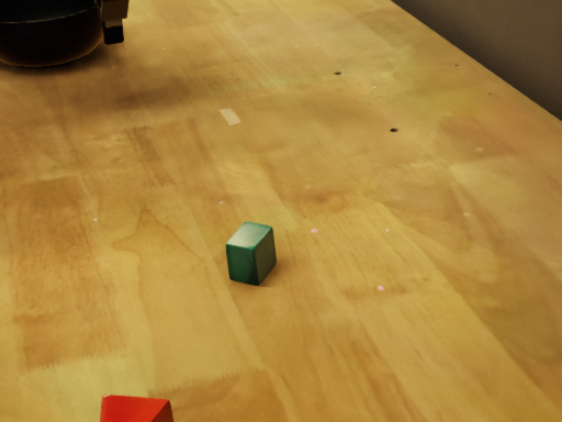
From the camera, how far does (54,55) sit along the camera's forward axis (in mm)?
1068

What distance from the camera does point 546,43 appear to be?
0.958 m

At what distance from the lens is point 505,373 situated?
59.7cm

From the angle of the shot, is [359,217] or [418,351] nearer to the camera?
[418,351]

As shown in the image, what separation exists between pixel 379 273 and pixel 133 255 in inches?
7.58

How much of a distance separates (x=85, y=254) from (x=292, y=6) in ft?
2.046

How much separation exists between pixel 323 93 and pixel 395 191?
224 mm

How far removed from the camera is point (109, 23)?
100.3 cm

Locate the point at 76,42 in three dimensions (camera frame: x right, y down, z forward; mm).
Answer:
(-233, -192, 1069)

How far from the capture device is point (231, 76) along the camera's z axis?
1.048 metres

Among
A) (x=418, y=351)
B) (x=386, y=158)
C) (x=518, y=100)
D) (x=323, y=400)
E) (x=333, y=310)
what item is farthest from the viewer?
(x=518, y=100)

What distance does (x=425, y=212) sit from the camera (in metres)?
0.773

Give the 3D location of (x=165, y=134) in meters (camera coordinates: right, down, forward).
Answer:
(-0.114, -0.075, 0.924)

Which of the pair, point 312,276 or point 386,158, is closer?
point 312,276

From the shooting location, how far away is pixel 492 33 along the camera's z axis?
3.475ft

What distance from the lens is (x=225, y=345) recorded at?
0.633 m

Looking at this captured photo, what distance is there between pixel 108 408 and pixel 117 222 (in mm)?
278
